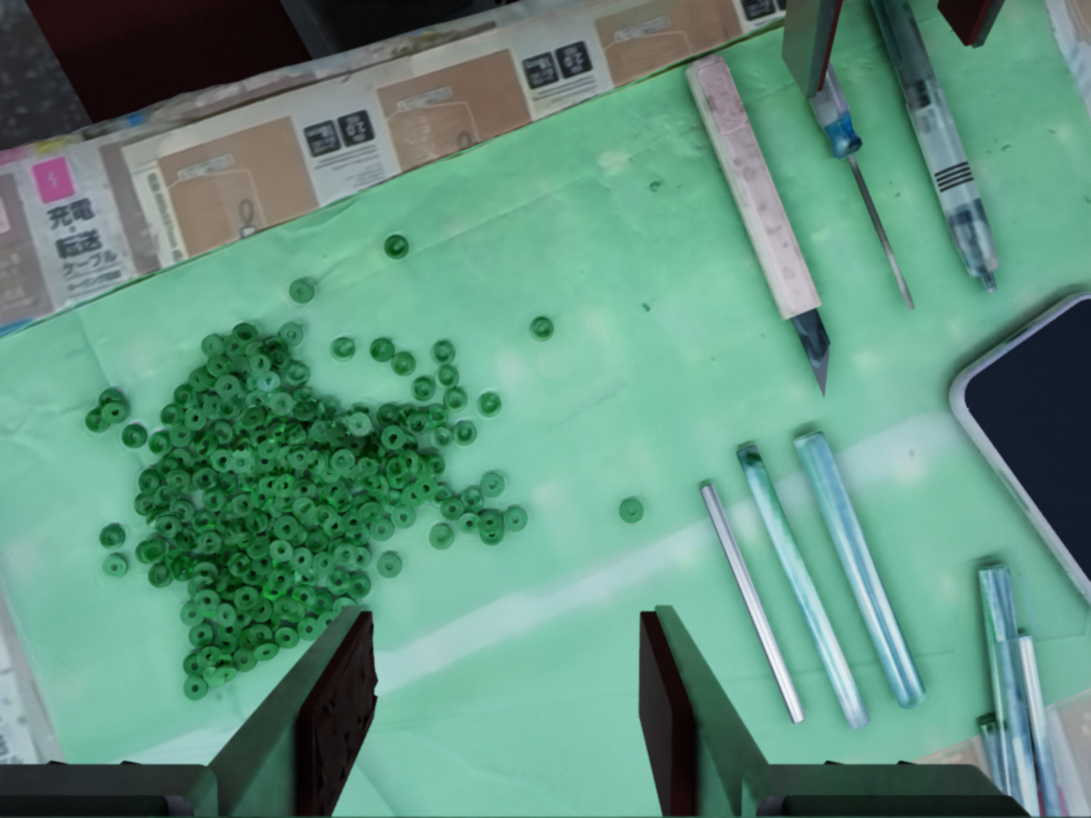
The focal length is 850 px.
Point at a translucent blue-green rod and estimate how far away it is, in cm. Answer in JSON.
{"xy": [840, 671], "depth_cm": 34.9}
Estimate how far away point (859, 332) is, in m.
0.357
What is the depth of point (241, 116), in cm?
35.7
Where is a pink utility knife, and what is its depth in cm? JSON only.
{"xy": [790, 284], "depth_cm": 34.6}
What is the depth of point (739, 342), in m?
0.357
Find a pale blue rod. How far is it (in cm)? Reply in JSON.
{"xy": [1041, 736], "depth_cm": 34.9}
